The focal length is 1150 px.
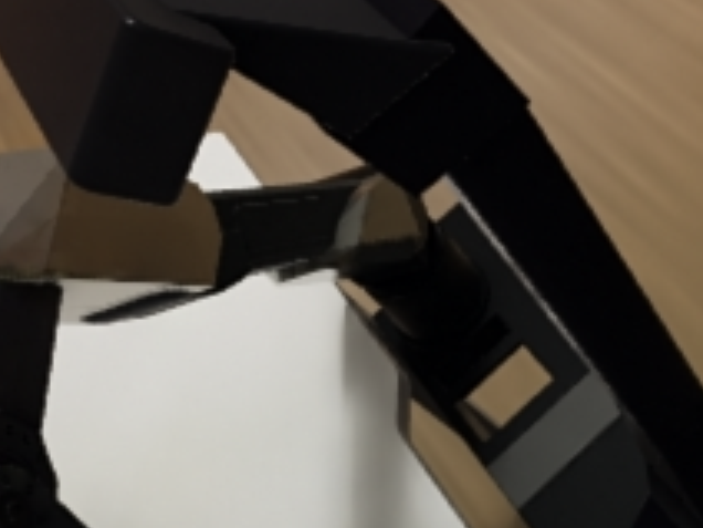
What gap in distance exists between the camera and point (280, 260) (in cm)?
72.2

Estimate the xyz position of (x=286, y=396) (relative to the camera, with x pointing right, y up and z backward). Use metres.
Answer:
(-0.045, -0.101, -0.897)

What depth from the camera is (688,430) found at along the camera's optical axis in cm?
61.5

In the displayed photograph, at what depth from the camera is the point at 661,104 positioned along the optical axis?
1842 millimetres

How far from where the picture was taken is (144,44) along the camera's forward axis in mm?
358

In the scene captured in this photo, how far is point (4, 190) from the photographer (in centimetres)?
53.1

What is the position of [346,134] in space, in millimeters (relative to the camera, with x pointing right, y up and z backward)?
(0, 44, -407)

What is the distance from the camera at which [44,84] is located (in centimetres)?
40.5

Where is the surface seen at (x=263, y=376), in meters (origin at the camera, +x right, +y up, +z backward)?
(-0.064, -0.088, -0.923)

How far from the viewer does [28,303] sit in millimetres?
518

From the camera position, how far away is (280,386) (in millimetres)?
906

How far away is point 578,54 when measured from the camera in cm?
201.8
